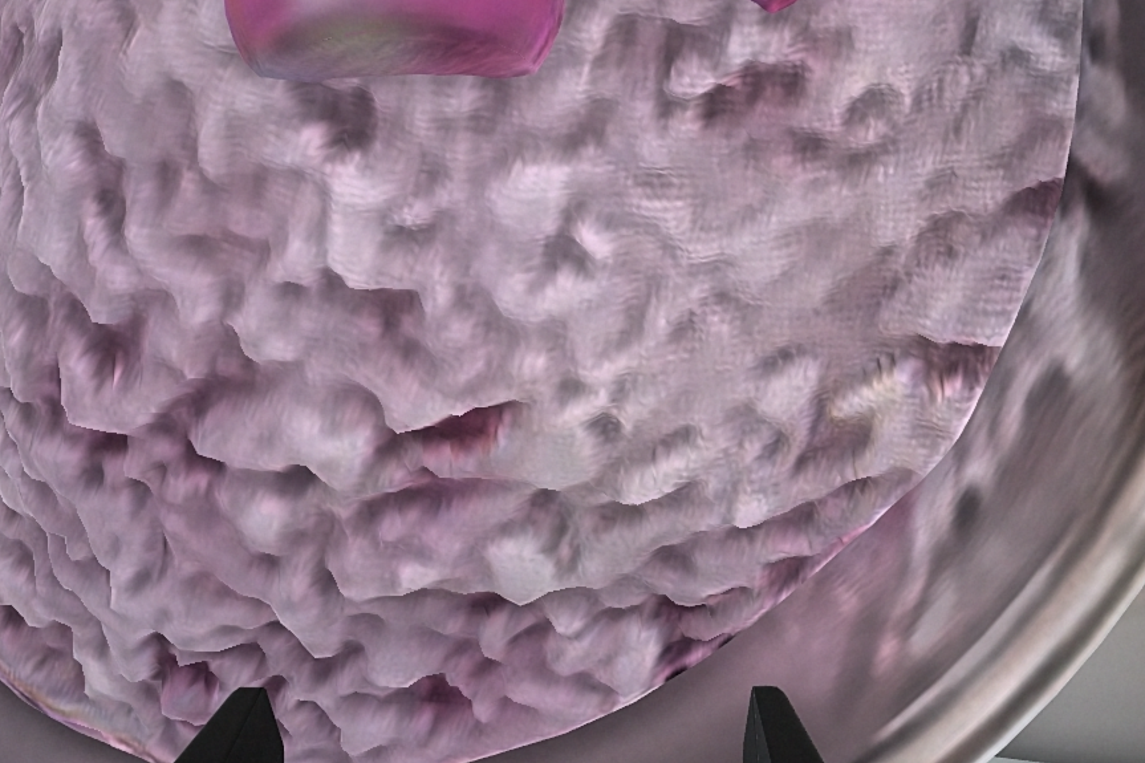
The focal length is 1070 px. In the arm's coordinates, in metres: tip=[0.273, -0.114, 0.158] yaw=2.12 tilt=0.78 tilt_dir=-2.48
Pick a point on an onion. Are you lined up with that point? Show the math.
Onion: pixel (342, 1)
Going straight down, the gripper lands at: (582, 629)
Gap right in the image ≈ -0.025 m
Gap up in the image ≈ 0.091 m
Image right, in the arm's axes = (cos(yaw), sin(yaw)) = (cos(2.12), sin(2.12)) = (-0.522, 0.853)
Image up, in the arm's axes = (-sin(yaw), cos(yaw)) = (-0.853, -0.522)
Move = gap right × image right + gap up × image up = -0.025 × (-0.522, 0.853) + 0.091 × (-0.853, -0.522) = (-0.065, -0.069) m
Goal = tip + move = (0.273, -0.114) + (-0.065, -0.069) = (0.208, -0.183) m
Length of the move = √((-0.065)² + (-0.069)²) = 0.095 m
Lined up (within 0.02 m)? 0.095 ≥ 0.02, so no
